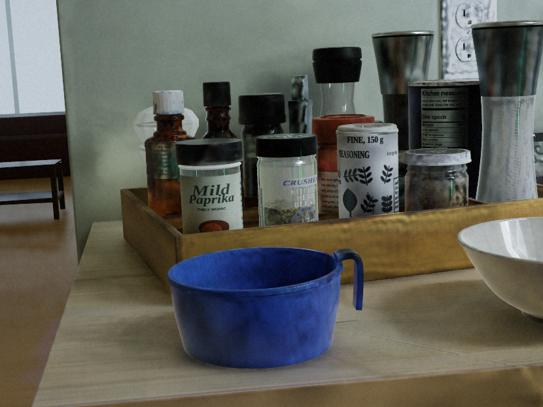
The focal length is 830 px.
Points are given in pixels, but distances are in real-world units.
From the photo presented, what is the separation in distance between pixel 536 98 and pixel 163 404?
72.6 cm

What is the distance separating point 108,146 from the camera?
948mm

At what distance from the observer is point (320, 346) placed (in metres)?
0.490

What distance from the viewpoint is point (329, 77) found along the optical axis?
83.5 centimetres

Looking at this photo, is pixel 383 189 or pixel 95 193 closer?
pixel 383 189

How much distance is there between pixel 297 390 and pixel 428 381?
0.240ft

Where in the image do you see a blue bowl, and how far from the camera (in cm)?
[275,283], 56.2 cm

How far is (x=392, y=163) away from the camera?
0.656m

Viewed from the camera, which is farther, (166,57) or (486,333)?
(166,57)

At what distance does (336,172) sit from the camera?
71.5 centimetres

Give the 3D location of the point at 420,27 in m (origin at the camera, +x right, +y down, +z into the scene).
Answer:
(0.175, -0.207, 0.978)

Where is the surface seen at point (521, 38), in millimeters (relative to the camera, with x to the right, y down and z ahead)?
(208, -138, 697)

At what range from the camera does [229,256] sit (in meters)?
0.559

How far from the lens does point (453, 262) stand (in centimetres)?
67.3

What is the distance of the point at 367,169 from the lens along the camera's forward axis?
0.650 metres

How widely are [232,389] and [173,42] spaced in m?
0.576

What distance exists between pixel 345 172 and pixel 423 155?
0.066 m

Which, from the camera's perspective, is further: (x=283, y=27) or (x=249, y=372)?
(x=283, y=27)
